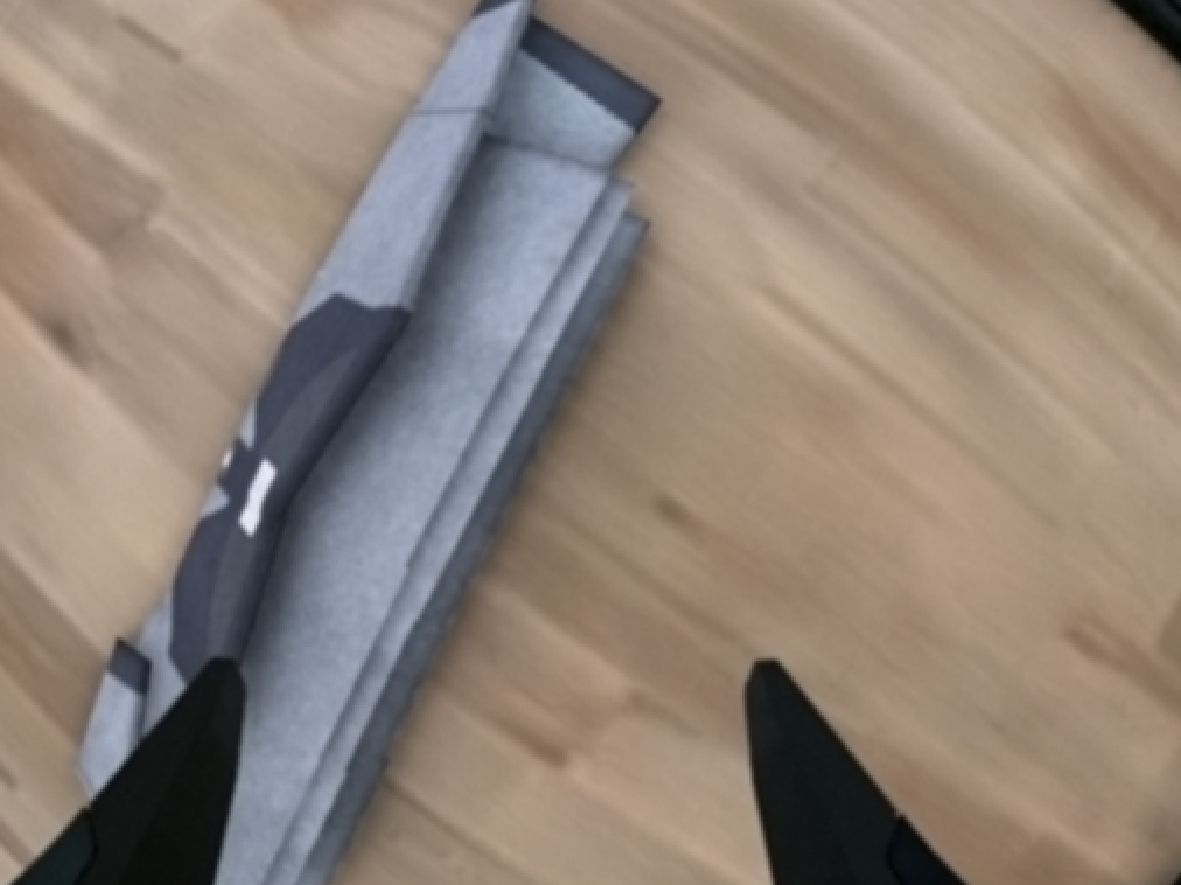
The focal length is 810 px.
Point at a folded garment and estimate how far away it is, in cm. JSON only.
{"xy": [313, 484], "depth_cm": 26.3}
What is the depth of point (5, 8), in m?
0.325
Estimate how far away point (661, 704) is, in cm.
27.1
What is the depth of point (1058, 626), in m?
0.259
